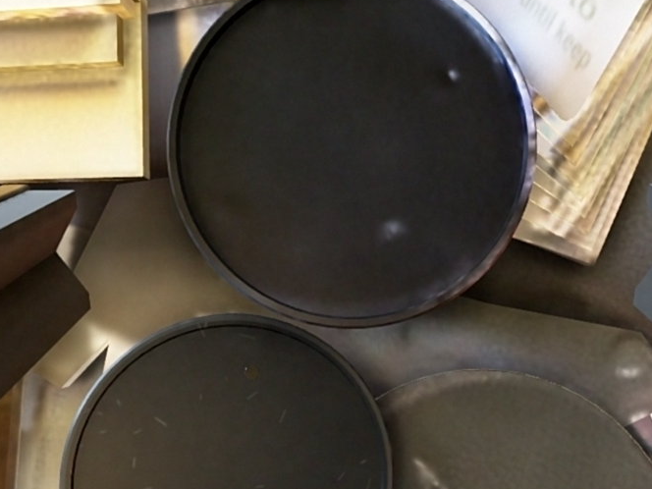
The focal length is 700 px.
How far off is the spot at pixel (x=369, y=164) from whoever took this picture? No need to be exact.
Answer:
6 in
How far is the black round lid at (x=343, y=122) from where the picture was taken? No need to be exact.
Answer:
6 in
Need depth of the spot at pixel (x=516, y=211) from the camera. No need to be exact.
Answer:
6 in
Any idea how far the spot at pixel (x=235, y=191) is from the spot at pixel (x=516, y=211)? No need to be exact.
Answer:
2 in
Tell me how far into the scene the spot at pixel (x=311, y=50) sits, measured from the camera. No need to be exact.
Answer:
6 in
In this picture, how far from the camera is the spot at pixel (x=625, y=27)? No need to be exact.
Answer:
6 in
